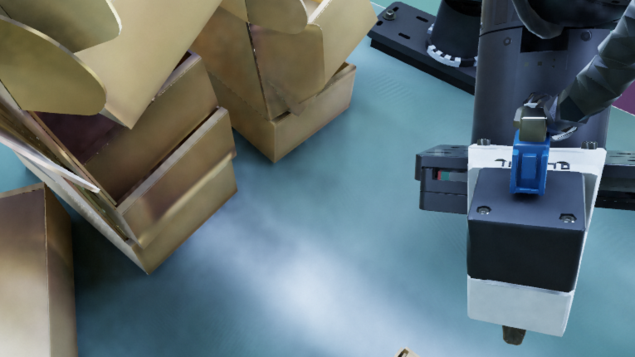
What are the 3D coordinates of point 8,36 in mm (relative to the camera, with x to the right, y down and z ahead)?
(-111, -51, 155)

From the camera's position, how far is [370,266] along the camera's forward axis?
385 mm

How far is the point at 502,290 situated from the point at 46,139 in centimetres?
21.5

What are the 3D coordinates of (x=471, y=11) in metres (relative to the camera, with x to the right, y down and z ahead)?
(0.149, -0.164, 0.466)

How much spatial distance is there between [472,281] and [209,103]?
0.792 ft

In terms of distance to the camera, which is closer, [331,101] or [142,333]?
[142,333]

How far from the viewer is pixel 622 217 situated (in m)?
0.43

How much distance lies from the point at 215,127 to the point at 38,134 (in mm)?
132

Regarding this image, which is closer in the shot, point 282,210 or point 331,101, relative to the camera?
point 282,210

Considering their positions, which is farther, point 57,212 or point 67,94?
point 57,212

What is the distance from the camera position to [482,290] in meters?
0.15

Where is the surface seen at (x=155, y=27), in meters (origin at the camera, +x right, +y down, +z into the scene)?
(-0.083, -0.077, 0.227)

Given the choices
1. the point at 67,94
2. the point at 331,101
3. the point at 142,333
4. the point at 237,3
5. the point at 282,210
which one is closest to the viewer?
the point at 67,94

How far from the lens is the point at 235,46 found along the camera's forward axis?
0.34 meters

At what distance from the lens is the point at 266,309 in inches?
14.05

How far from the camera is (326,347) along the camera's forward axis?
0.34 metres

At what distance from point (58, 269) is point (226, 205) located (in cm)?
14.9

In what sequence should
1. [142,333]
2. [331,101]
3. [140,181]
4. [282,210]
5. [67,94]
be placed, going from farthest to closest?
[331,101] → [282,210] → [140,181] → [142,333] → [67,94]

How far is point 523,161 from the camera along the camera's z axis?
13.5 centimetres

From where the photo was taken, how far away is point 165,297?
0.36m

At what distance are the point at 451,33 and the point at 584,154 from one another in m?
0.33

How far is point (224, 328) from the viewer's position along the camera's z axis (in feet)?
1.13

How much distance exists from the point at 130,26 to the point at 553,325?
21.4 cm
